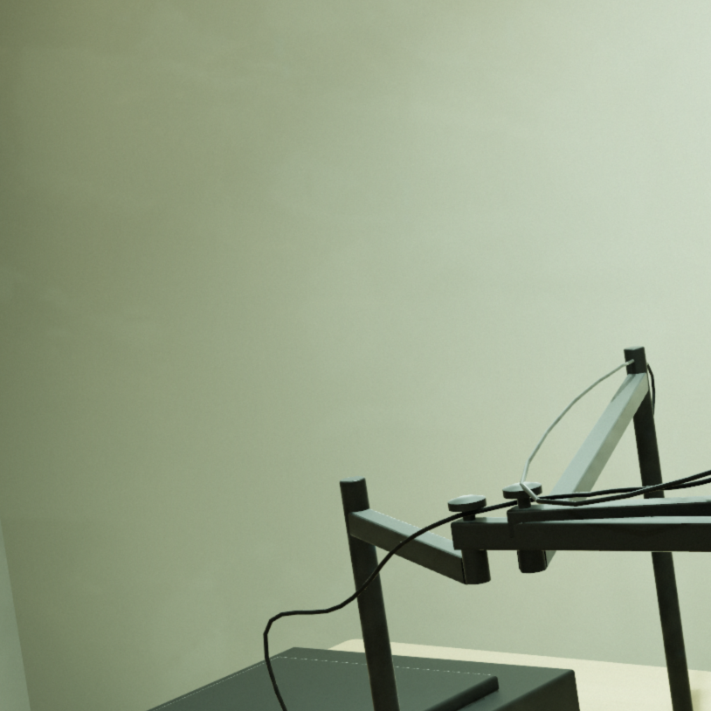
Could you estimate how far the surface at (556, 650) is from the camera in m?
3.60
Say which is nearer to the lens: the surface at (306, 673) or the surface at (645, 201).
surface at (306, 673)
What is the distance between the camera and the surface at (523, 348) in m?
3.52
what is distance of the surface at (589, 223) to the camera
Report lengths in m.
3.39
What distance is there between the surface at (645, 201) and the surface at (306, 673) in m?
1.19
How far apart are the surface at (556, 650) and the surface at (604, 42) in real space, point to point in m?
1.05
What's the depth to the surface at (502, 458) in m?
3.59
